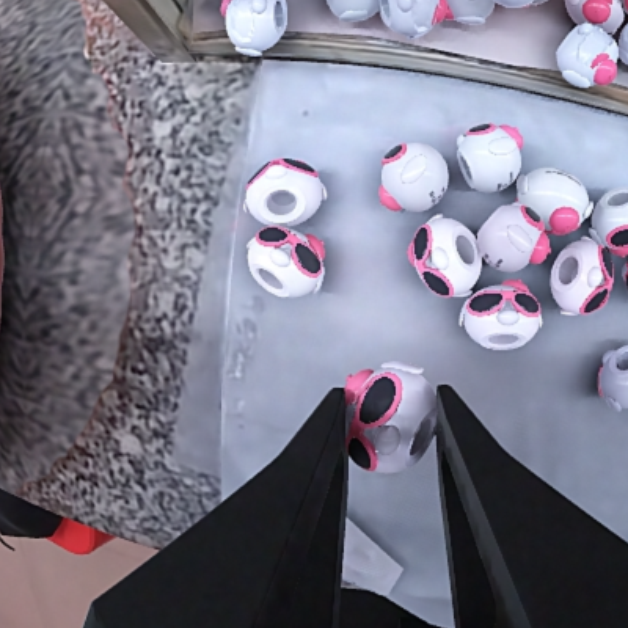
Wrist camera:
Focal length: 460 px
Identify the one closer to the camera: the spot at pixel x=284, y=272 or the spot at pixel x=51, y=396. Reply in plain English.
The spot at pixel x=284, y=272 is the nearer one.
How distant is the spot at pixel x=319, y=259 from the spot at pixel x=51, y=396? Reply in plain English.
Estimated: 145 mm.
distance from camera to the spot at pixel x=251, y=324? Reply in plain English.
The spot at pixel x=251, y=324 sits about 169 mm away.
